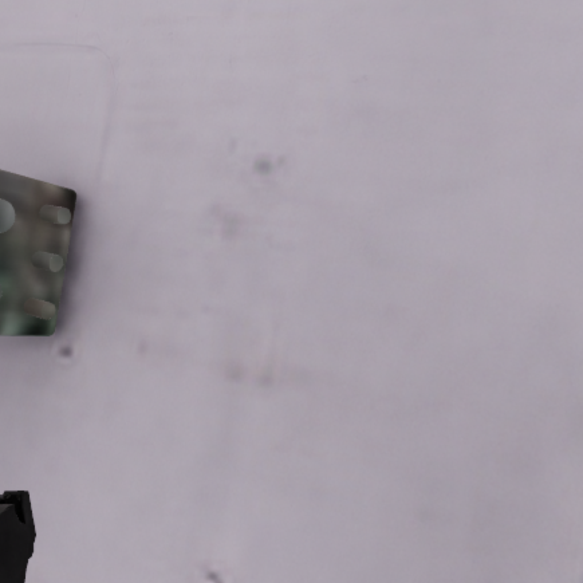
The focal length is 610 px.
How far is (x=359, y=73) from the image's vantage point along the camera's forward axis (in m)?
0.262

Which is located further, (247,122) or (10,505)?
(247,122)

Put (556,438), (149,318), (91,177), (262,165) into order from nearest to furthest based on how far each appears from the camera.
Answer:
(556,438)
(262,165)
(149,318)
(91,177)

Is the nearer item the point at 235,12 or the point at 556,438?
the point at 556,438

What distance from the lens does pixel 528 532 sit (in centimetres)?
23.0

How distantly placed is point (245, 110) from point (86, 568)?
234mm

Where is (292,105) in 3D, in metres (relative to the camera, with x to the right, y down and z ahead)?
(0.001, -0.085, 0.274)

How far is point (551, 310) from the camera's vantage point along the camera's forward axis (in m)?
0.229

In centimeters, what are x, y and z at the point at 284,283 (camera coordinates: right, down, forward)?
(-0.3, -0.4, 27.1)

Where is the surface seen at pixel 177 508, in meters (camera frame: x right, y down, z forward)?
(-0.052, 0.099, 0.288)

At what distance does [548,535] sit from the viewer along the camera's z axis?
227 millimetres

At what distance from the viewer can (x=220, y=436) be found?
281mm

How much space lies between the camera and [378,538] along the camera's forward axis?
251mm

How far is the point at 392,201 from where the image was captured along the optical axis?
254 millimetres

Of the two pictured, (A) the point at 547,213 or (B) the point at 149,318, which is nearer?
(A) the point at 547,213

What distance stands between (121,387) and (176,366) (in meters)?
0.034

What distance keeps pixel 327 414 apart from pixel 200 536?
8.3cm

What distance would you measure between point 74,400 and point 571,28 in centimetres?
28.5

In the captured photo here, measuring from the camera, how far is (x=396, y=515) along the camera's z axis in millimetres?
249

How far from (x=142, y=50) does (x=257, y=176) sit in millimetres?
101

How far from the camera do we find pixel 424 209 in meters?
0.249

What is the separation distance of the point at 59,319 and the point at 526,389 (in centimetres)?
23.2

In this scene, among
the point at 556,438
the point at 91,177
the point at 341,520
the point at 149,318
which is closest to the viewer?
the point at 556,438
